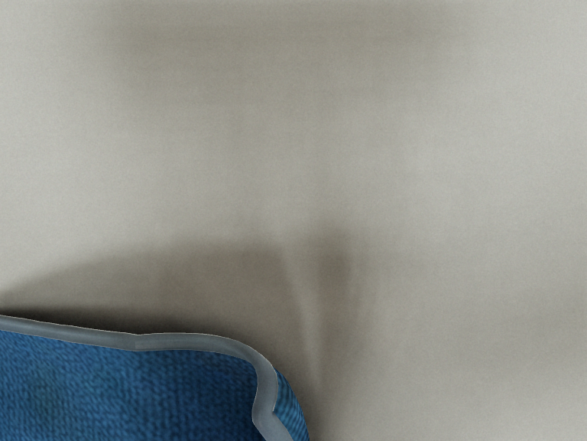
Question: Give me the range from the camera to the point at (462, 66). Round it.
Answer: 11 centimeters or so.

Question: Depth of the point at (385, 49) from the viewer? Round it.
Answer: About 11 centimeters from the camera.

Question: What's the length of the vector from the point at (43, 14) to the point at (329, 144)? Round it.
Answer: My estimate is 7 centimeters.

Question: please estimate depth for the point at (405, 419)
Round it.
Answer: I'd say 13 centimeters.

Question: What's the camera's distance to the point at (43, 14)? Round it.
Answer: Looks like 12 centimeters.

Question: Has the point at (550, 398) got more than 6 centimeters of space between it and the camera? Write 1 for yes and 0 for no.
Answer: 1

